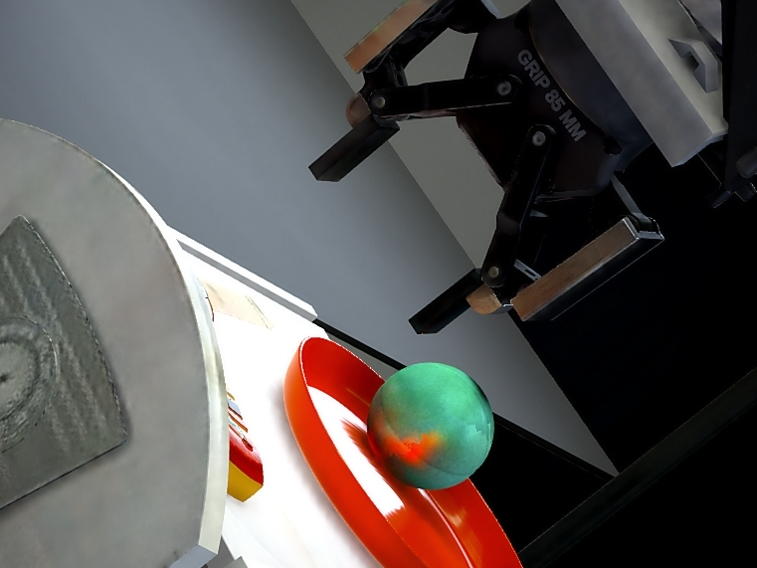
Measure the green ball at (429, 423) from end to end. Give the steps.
Actual span ≈ 6.6 cm
Edge pixels: (386, 380), (475, 469)
Span in pixels = sqrt((475 - 386)^2 + (469 - 380)^2) = 126 px
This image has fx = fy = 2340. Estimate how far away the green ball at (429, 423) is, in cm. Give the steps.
Distance from the camera = focal length * actual span / span in pixels = 2340 * 6.6 / 126 = 122.6 cm
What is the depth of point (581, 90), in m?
0.908
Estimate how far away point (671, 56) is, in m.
0.834
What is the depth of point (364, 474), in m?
1.182
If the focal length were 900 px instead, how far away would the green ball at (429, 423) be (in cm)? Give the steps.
Distance from the camera = focal length * actual span / span in pixels = 900 * 6.6 / 126 = 47.1 cm
